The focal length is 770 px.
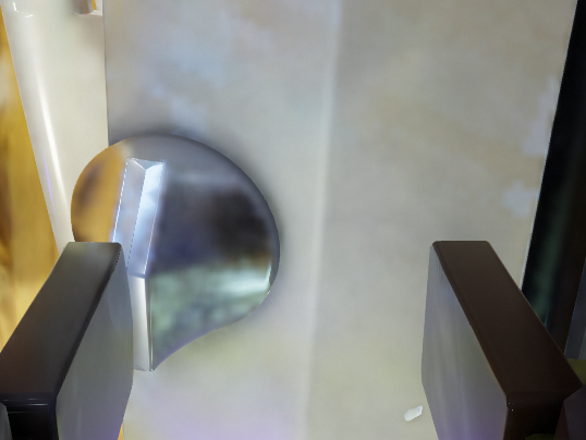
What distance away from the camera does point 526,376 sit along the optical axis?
0.217 feet

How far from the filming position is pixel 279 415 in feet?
0.627

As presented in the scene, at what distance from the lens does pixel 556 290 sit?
0.223 meters

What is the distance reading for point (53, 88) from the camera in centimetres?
23.2

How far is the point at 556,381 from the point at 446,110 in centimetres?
10.6

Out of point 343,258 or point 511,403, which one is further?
point 343,258

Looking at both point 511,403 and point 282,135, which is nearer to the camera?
point 511,403

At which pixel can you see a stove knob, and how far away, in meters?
[194,289], 0.166 meters

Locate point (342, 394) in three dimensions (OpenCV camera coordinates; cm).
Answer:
(1.2, 4.3, 18.7)

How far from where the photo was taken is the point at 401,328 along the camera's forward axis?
181 millimetres

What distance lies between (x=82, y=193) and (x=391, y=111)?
0.073 meters

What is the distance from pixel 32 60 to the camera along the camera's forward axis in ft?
0.750

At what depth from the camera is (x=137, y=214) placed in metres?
0.161

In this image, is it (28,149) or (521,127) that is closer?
(521,127)

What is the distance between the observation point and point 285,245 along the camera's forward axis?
177mm

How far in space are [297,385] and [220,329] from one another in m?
0.024

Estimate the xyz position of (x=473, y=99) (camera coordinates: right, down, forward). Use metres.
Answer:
(0.038, -0.025, 0.163)

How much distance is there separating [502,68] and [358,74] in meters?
0.029
